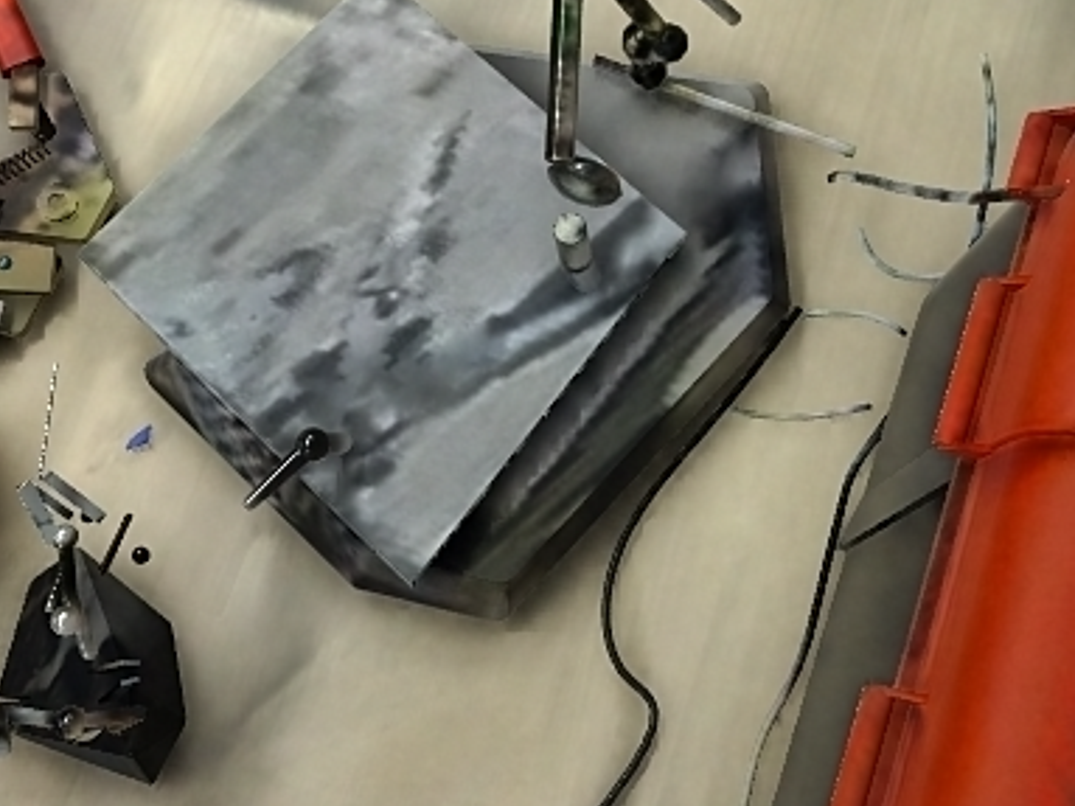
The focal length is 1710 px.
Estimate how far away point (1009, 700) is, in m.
0.380
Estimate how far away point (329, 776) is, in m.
0.543
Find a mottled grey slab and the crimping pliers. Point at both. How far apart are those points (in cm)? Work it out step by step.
Mottled grey slab: pixel (380, 150), depth ≈ 57.0 cm
Crimping pliers: pixel (57, 203), depth ≈ 57.7 cm
Offset in the image plane ≈ 11.1 cm
Depth offset = 57.7 − 57.0 = 0.7 cm
Total distance = √(offset in the image plane² + depth offset²) = √(11.1² + 0.7²) = 11.1 cm
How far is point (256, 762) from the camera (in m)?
0.541
